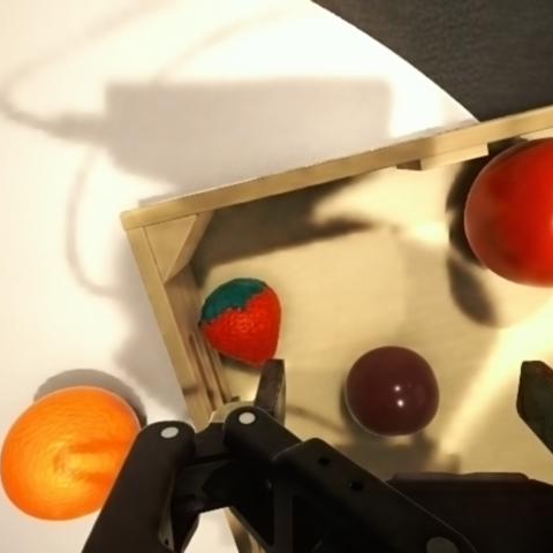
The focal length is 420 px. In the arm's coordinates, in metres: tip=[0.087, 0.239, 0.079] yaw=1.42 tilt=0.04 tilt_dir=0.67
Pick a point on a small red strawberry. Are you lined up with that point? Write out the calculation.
Small red strawberry: at (248, 311)
Where the gripper would land: (361, 297)
Offset right in the image ≈ -0.064 m
Offset up in the image ≈ 0.004 m
Image right, in the arm's axes = (cos(yaw), sin(yaw)) = (cos(1.42), sin(1.42)) = (0.150, 0.989)
Image up, in the arm's axes = (-sin(yaw), cos(yaw)) = (-0.989, 0.150)
Move = offset right × image right + offset up × image up = -0.064 × (0.150, 0.989) + 0.004 × (-0.989, 0.150) = (-0.014, -0.063) m
Goal = tip + move = (0.087, 0.239) + (-0.014, -0.063) = (0.073, 0.176) m
Distance to move = √((-0.014)² + (-0.063)²) = 0.065 m
Lined up (within 0.02 m)? 0.065 ≥ 0.02, so no
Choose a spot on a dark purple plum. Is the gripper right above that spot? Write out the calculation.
Dark purple plum: at (403, 383)
Where the gripper would land: (361, 297)
Offset right in the image ≈ 0.016 m
Offset up in the image ≈ -0.033 m
Image right, in the arm's axes = (cos(yaw), sin(yaw)) = (cos(1.42), sin(1.42)) = (0.150, 0.989)
Image up, in the arm's axes = (-sin(yaw), cos(yaw)) = (-0.989, 0.150)
Move = offset right × image right + offset up × image up = 0.016 × (0.150, 0.989) + (-0.033) × (-0.989, 0.150) = (0.035, 0.011) m
Goal = tip + move = (0.087, 0.239) + (0.035, 0.011) = (0.122, 0.250) m
Distance to move = √(0.035² + 0.011²) = 0.037 m
Lined up (within 0.02 m)? 0.037 ≥ 0.02, so no
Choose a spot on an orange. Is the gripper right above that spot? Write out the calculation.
Orange: at (65, 452)
Where the gripper would land: (361, 297)
Offset right in the image ≈ -0.156 m
Offset up in the image ≈ -0.062 m
Image right, in the arm's axes = (cos(yaw), sin(yaw)) = (cos(1.42), sin(1.42)) = (0.150, 0.989)
Image up, in the arm's axes = (-sin(yaw), cos(yaw)) = (-0.989, 0.150)
Move = offset right × image right + offset up × image up = -0.156 × (0.150, 0.989) + (-0.062) × (-0.989, 0.150) = (0.038, -0.164) m
Goal = tip + move = (0.087, 0.239) + (0.038, -0.164) = (0.125, 0.075) m
Distance to move = √(0.038² + (-0.164)²) = 0.168 m
Lined up (within 0.02 m)? 0.168 ≥ 0.02, so no
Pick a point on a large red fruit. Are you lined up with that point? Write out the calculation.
Large red fruit: at (527, 201)
Where the gripper would land: (361, 297)
Offset right in the image ≈ 0.059 m
Offset up in the image ≈ 0.063 m
Image right, in the arm's axes = (cos(yaw), sin(yaw)) = (cos(1.42), sin(1.42)) = (0.150, 0.989)
Image up, in the arm's axes = (-sin(yaw), cos(yaw)) = (-0.989, 0.150)
Move = offset right × image right + offset up × image up = 0.059 × (0.150, 0.989) + 0.063 × (-0.989, 0.150) = (-0.053, 0.068) m
Goal = tip + move = (0.087, 0.239) + (-0.053, 0.068) = (0.034, 0.307) m
Distance to move = √((-0.053)² + 0.068²) = 0.086 m
Lined up (within 0.02 m)? 0.086 ≥ 0.02, so no
